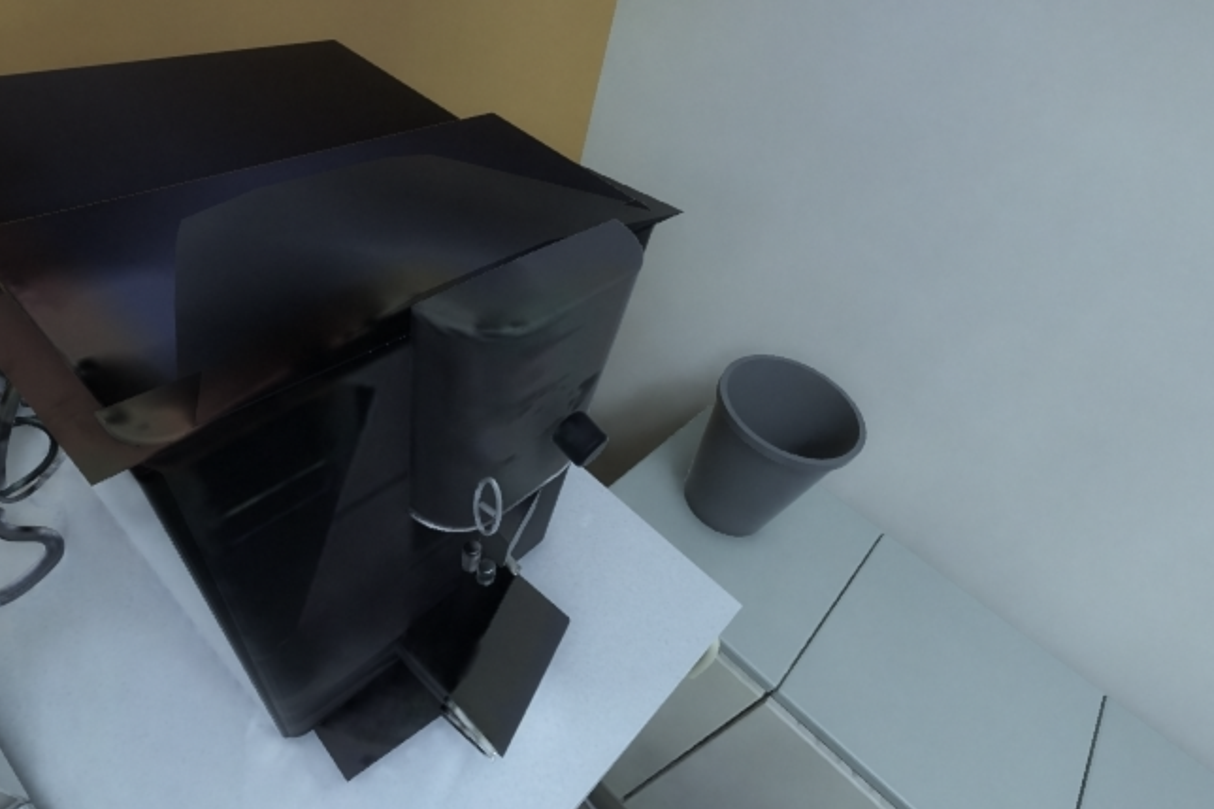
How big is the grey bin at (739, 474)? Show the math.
Physical span: about 24.3 cm
Edge pixels: (684, 492), (832, 381)
Apparent span = sqrt((832 - 684)^2 + (492 - 381)^2) = 185 px
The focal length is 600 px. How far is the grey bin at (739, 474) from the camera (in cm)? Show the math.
Distance = focal length * physical span / apparent span = 600 * 24.3 / 185 = 78.8 cm
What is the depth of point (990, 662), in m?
0.803
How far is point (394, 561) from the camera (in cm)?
35.5
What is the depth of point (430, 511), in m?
0.314
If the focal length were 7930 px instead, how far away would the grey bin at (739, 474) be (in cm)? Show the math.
Distance = focal length * physical span / apparent span = 7930 * 24.3 / 185 = 1041.6 cm
